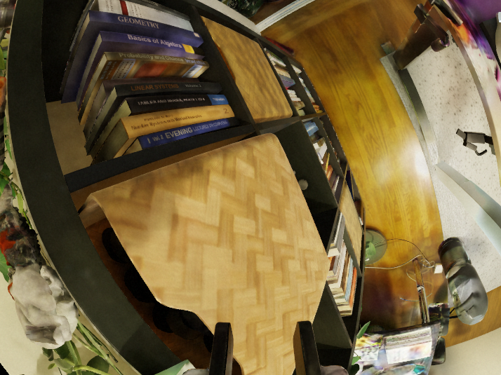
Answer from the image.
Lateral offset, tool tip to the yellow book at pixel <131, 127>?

left: 0.149 m

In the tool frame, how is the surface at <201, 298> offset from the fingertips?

left: 0.048 m; down: 0.036 m; forward: 0.051 m

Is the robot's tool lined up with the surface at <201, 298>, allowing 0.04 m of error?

no

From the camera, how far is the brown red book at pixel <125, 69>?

0.254 m

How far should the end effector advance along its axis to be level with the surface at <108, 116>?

0.198 m

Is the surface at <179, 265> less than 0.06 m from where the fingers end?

no

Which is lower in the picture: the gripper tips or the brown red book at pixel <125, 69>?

the gripper tips

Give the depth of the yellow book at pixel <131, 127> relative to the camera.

0.221 m

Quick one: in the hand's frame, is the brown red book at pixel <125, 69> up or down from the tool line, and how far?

up: 0.178 m

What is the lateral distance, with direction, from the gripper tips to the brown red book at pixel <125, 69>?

left: 0.196 m

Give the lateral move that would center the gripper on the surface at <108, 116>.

left: 0.209 m

